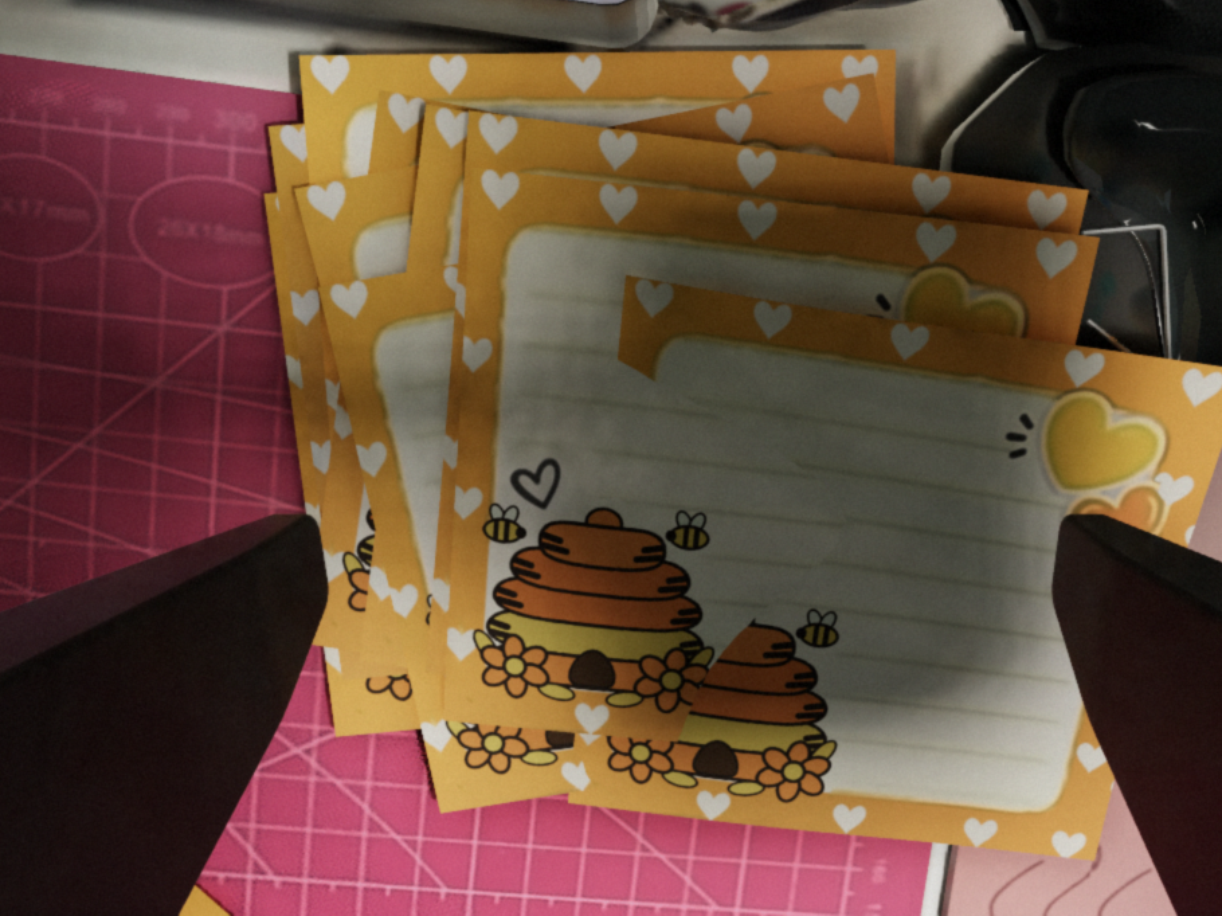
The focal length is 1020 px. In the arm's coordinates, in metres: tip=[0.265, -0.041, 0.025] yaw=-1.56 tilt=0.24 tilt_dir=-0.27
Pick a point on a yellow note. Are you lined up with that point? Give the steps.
Yellow note: pixel (948, 723)
Spot straight below the gripper: (679, 465)
Gap right in the picture ≈ 0.047 m
Gap up in the picture ≈ -0.047 m
Picture right, in the arm's axes = (cos(yaw), sin(yaw)) = (cos(-1.56), sin(-1.56)) = (0.011, -1.000)
Picture up, in the arm's axes = (-sin(yaw), cos(yaw)) = (1.000, 0.011)
Move = gap right · picture right + gap up · picture up = 0.047 · (0.011, -1.000) + (-0.047) · (1.000, 0.011) = (-0.046, -0.048) m
Goal = tip + move = (0.265, -0.041) + (-0.046, -0.048) = (0.219, -0.089) m
Length of the move = √((-0.046)² + (-0.048)²) = 0.066 m
Lined up (within 0.02 m)? 0.066 ≥ 0.02, so no
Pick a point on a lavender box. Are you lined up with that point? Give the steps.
Lavender box: pixel (467, 14)
Spot straight below the gripper: (679, 465)
Gap right in the picture ≈ -0.033 m
Gap up in the picture ≈ 0.072 m
Picture right, in the arm's axes = (cos(yaw), sin(yaw)) = (cos(-1.56), sin(-1.56)) = (0.011, -1.000)
Picture up, in the arm's axes = (-sin(yaw), cos(yaw)) = (1.000, 0.011)
Move = gap right · picture right + gap up · picture up = -0.033 · (0.011, -1.000) + 0.072 · (1.000, 0.011) = (0.072, 0.034) m
Goal = tip + move = (0.265, -0.041) + (0.072, 0.034) = (0.337, -0.007) m
Length of the move = √(0.072² + 0.034²) = 0.080 m
Lined up (within 0.02 m)? 0.080 ≥ 0.02, so no
